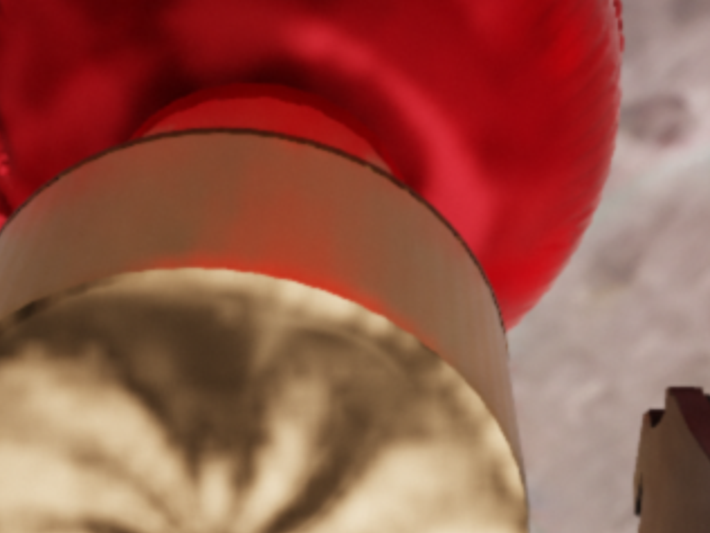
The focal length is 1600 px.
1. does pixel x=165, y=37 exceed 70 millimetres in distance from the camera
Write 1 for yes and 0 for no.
1
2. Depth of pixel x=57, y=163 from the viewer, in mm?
163
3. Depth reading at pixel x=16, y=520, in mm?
119
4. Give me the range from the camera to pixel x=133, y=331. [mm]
111
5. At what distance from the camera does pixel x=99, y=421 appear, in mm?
114
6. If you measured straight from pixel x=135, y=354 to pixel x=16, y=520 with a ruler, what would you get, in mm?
18
